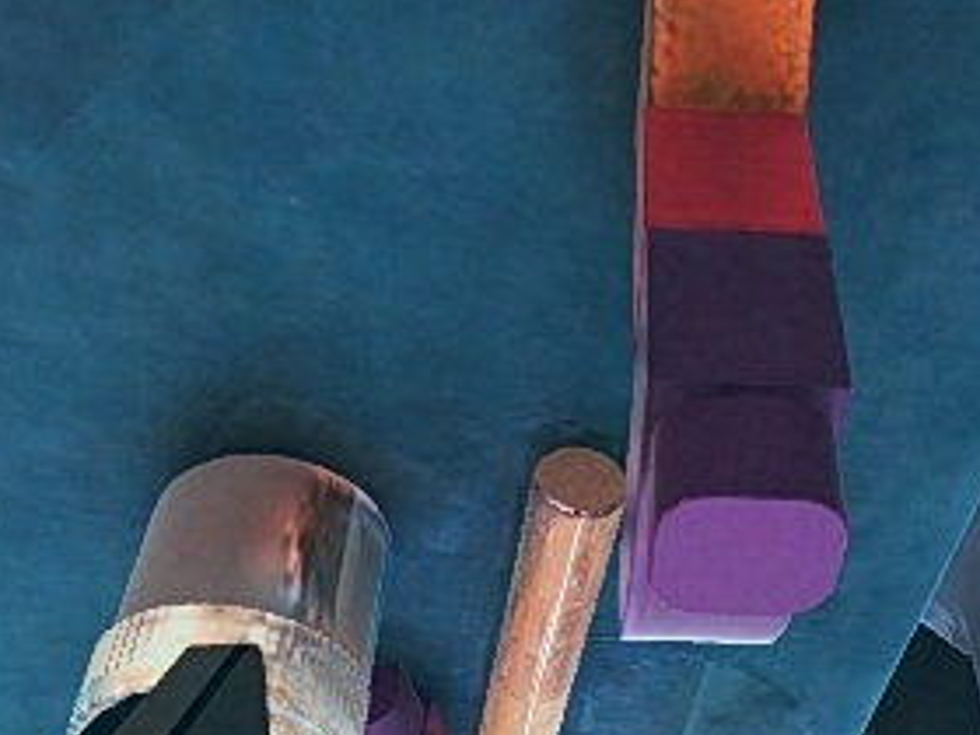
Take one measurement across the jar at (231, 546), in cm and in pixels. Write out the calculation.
True span ≈ 6.7 cm
Edge pixels: (147, 525), (384, 585)
Span in the image = √((384 - 147)² + (585 - 525)²) = 244 px
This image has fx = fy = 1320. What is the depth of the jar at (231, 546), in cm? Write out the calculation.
Depth = focal length · true span / span in the image = 1320 · 6.7 / 244 = 36.2 cm
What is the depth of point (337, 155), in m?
0.309
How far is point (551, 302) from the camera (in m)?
0.340
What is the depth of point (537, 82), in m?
0.296
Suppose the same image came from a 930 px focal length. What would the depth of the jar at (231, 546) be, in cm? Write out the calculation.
Depth = focal length · true span / span in the image = 930 · 6.7 / 244 = 25.5 cm
